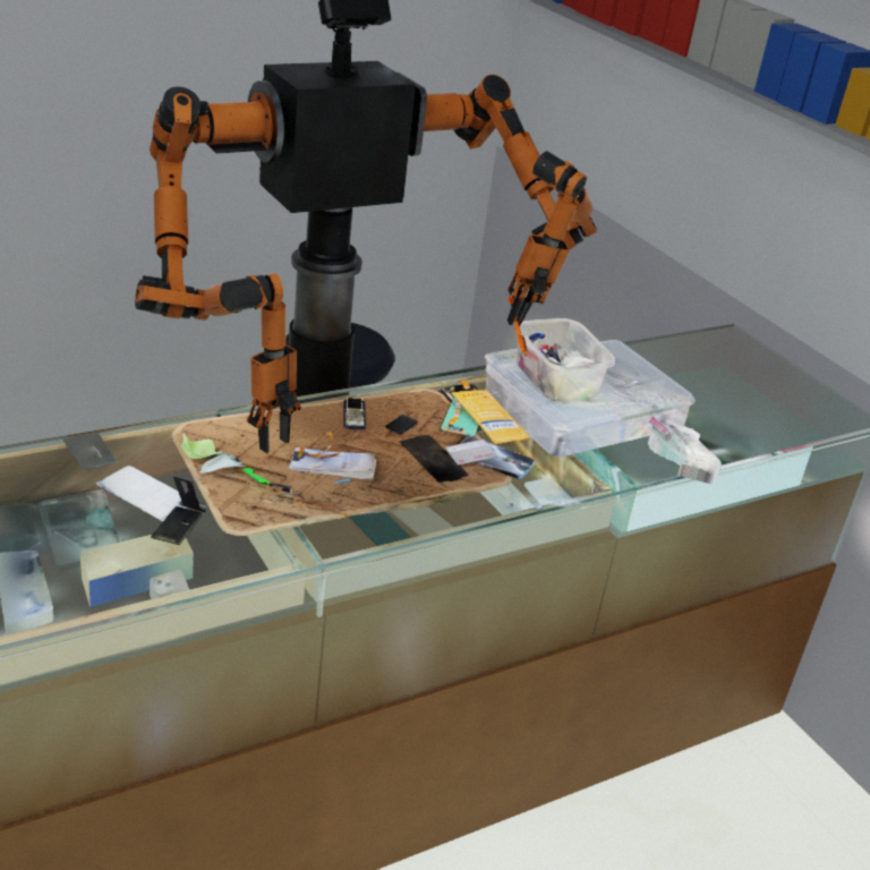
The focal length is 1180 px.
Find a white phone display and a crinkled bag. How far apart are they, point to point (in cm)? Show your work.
White phone display: pixel (334, 460), depth ≈ 238.2 cm
Crinkled bag: pixel (692, 467), depth ≈ 249.1 cm
Gap across the image ≈ 74.9 cm
Depth gap = 249.1 - 238.2 = 10.9 cm
Total distance = √(gap across the image² + depth gap²) = √(74.9² + 10.9²) = 75.7 cm
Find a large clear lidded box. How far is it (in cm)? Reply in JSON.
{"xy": [570, 441], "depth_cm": 250.4}
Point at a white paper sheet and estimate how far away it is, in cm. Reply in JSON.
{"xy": [124, 484], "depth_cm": 224.8}
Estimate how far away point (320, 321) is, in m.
2.76
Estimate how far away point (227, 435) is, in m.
2.42
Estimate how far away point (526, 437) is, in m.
2.56
